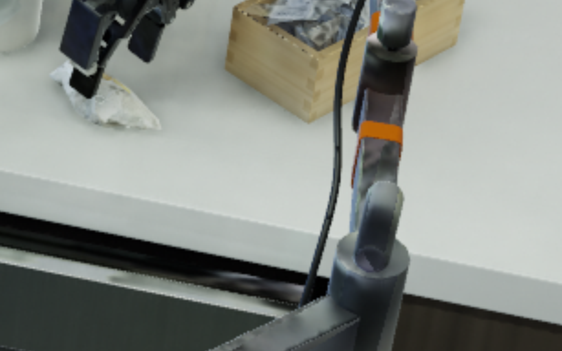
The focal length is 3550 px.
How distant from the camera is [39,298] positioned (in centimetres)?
263.3

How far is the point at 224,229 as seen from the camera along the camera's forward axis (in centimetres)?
261.9

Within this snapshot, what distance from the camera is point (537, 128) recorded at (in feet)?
9.02

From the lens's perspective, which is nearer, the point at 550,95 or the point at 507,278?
the point at 507,278

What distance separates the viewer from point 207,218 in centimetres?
261.6

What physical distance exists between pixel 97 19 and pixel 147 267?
0.20m

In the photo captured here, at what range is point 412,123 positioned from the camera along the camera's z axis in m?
2.73

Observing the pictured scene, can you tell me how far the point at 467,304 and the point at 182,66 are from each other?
30.9 centimetres

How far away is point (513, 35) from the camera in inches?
112.08

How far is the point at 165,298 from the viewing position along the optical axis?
8.578ft

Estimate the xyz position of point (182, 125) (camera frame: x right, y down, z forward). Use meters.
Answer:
(-0.075, -0.038, 2.693)

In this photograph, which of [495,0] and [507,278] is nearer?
[507,278]

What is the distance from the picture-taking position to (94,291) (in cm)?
262.1

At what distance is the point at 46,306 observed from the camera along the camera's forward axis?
2636 mm

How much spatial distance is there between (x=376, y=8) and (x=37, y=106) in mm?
679

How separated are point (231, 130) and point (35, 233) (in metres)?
0.17

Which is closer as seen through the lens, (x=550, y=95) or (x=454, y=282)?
(x=454, y=282)

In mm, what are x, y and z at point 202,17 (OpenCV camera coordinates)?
(-62, -125, 2812)

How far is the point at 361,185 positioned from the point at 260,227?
680 mm

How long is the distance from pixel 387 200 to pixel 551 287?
2.430 feet

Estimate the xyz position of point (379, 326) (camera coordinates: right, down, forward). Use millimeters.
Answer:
(52, 80, 1885)
